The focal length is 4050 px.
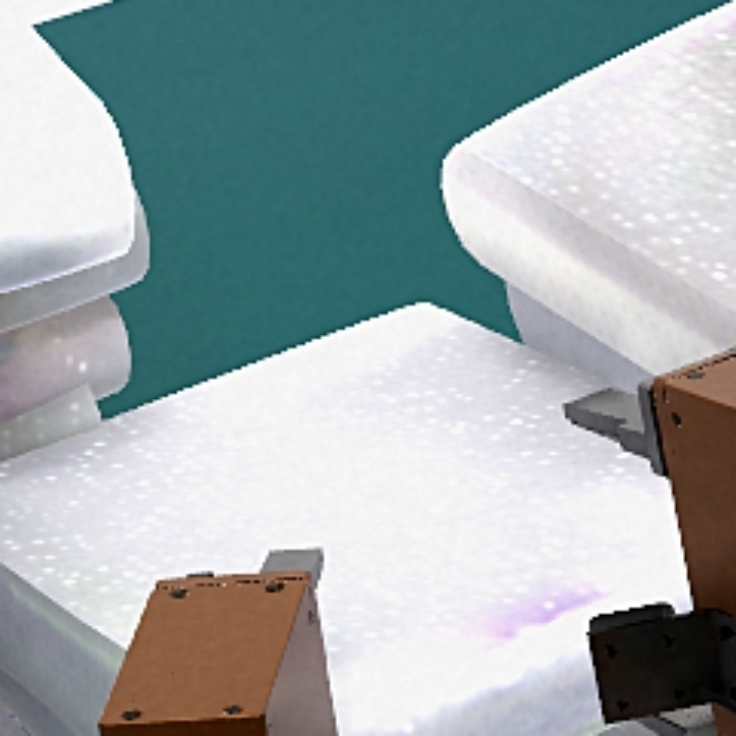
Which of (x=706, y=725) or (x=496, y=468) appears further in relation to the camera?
(x=496, y=468)

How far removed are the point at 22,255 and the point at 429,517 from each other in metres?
0.161

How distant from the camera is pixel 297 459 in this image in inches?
52.88

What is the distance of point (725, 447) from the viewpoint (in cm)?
108.2

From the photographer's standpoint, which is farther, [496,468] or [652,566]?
[496,468]

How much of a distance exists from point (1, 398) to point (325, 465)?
13.0 cm

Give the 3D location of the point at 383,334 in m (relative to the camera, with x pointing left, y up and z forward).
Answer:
(-0.005, 0.012, 1.435)

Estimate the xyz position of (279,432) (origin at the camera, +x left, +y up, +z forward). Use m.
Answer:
(0.030, -0.022, 1.369)

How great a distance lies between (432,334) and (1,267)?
18.0cm

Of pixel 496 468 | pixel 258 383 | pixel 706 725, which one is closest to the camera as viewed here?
pixel 706 725

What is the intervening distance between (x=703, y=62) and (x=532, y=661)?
0.265 metres

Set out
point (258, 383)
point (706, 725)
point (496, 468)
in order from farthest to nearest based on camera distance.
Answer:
point (258, 383)
point (496, 468)
point (706, 725)

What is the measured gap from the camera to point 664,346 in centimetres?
129.1

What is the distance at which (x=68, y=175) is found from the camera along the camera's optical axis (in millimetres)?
1317

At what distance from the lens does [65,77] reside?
1351 mm

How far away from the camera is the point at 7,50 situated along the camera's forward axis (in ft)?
4.496

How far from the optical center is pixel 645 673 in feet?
3.668

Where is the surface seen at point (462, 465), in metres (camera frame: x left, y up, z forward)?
(-0.031, -0.032, 1.314)

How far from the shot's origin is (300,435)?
136.3cm

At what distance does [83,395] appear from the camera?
1.409m

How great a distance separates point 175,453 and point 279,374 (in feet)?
0.219

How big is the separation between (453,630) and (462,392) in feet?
0.602
